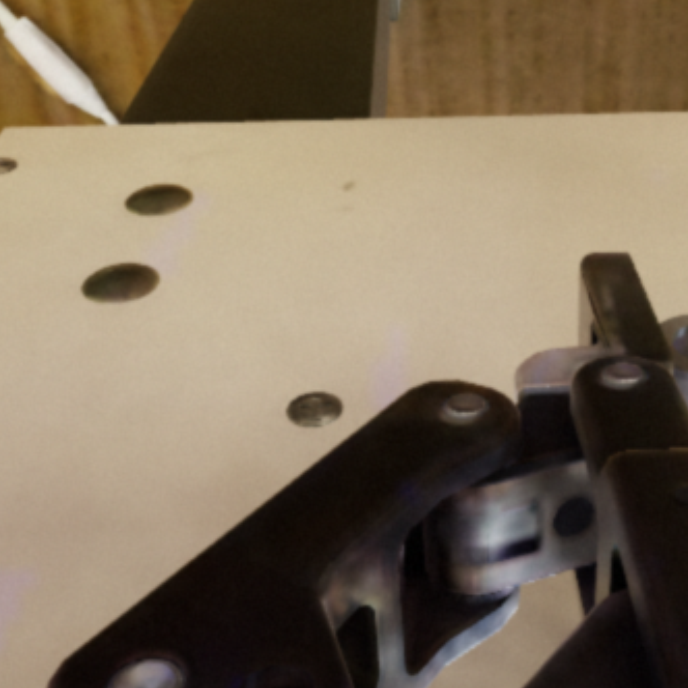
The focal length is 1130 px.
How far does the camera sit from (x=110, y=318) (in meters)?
0.306

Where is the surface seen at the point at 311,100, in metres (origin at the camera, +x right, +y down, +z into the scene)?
(-0.014, -0.107, 0.495)

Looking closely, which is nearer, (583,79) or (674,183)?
(674,183)

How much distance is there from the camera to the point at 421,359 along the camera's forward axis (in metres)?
0.279

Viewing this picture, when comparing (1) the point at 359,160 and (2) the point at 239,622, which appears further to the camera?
(1) the point at 359,160

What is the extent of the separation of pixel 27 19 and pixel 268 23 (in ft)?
1.514

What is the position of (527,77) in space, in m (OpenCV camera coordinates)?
(0.161, -0.234, 0.975)

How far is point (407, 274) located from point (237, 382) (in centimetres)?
6.4

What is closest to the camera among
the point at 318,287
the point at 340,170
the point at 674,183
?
the point at 318,287

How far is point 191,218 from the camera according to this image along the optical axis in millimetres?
351

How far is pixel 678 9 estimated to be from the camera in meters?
0.930

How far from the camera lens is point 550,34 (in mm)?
952

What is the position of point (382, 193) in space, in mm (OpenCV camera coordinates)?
(12, -48, 357)

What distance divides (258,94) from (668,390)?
0.408 metres

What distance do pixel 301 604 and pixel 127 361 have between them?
201 millimetres

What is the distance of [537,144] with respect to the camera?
381mm

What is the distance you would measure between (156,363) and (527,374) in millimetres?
164

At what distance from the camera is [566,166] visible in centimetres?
36.4

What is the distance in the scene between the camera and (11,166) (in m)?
0.390

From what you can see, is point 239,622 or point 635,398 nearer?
point 239,622

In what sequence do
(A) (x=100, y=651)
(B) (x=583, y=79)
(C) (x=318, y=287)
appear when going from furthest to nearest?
(B) (x=583, y=79) > (C) (x=318, y=287) > (A) (x=100, y=651)

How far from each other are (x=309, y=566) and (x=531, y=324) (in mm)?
198

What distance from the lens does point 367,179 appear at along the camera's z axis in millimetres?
366
